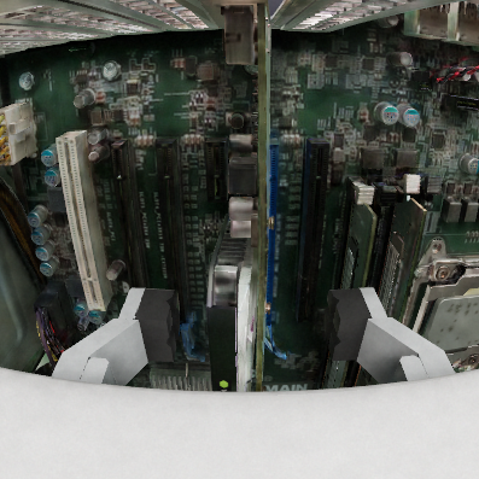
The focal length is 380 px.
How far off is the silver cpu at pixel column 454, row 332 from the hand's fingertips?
roughly 139 millimeters
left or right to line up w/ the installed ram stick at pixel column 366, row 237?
right
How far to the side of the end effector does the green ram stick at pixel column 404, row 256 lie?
right by 64 millimeters
